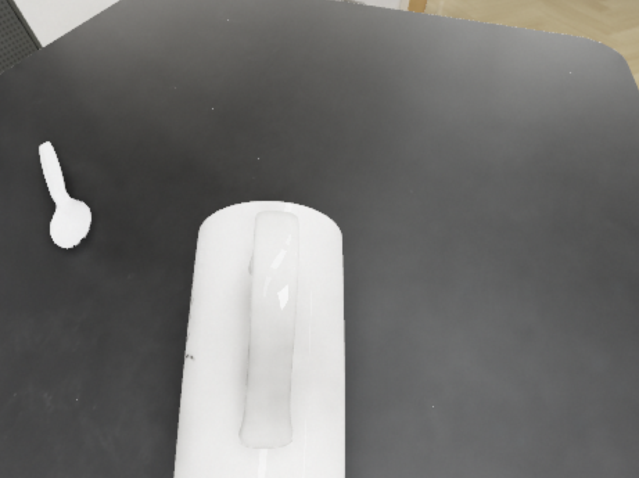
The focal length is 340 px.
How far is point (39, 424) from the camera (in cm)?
18.7
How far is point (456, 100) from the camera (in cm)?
37.2
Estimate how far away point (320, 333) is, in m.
0.152
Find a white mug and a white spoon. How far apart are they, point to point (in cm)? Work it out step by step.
White mug: at (262, 460), depth ≈ 12.1 cm
White spoon: at (68, 227), depth ≈ 26.3 cm
Difference across the image ≈ 18.7 cm
Depth difference = 26.3 − 12.1 = 14.2 cm
Total distance = √(difference across the image² + depth difference²) = √(18.7² + 14.2²) = 23.5 cm
